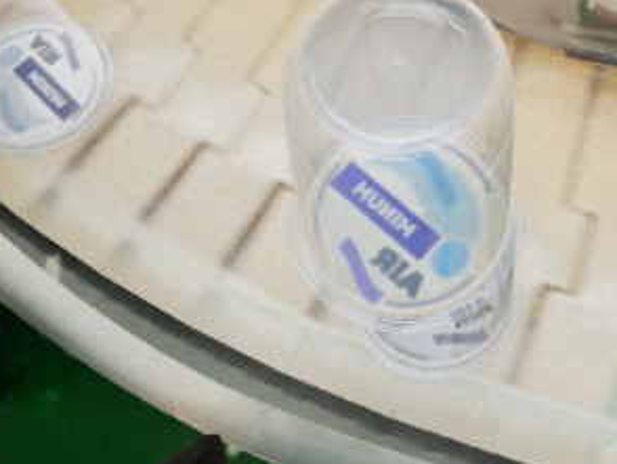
Given the point at 469,383 and the curved guide rail located at 164,381, return the one closer to the camera.

Of the point at 469,383 and the curved guide rail located at 164,381, the shallower in depth is the curved guide rail located at 164,381.

Compared with the point at 259,82, is the point at 609,200 farther from the camera? (yes/no)

no

Estimate, in the real 3D scene, the distance from the point at 259,82 to the curved guide rail located at 164,381. Give it in cm.

distance from the point at 259,82 to the curved guide rail located at 164,381 is roughly 14.9 cm

Which is nearer to us in this shot, the point at 171,47 or the point at 519,385?

In the depth comparison of the point at 171,47 and the point at 519,385, the closer one is the point at 519,385.

